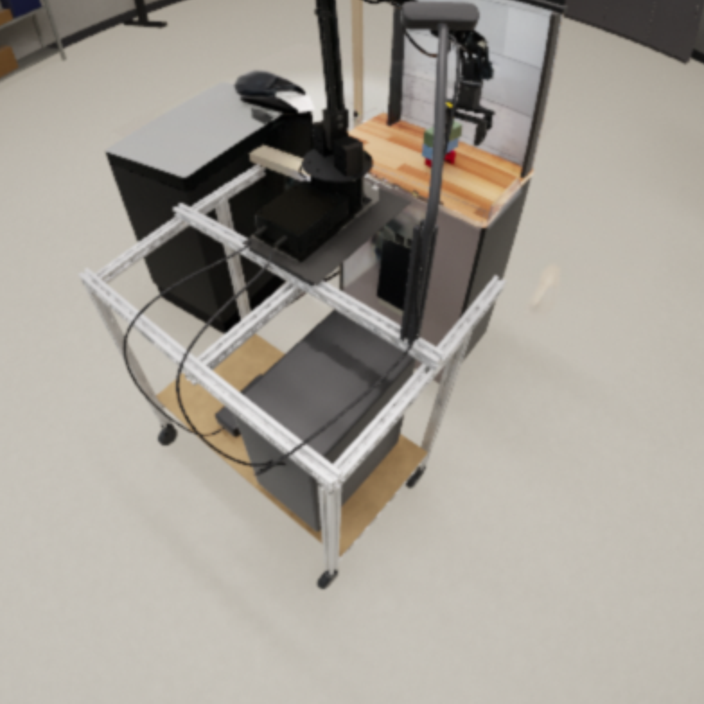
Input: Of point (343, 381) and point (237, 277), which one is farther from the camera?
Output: point (237, 277)
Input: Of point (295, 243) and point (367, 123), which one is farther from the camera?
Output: point (367, 123)
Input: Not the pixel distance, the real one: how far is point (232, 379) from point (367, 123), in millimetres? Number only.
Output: 671
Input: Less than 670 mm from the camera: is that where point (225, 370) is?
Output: no
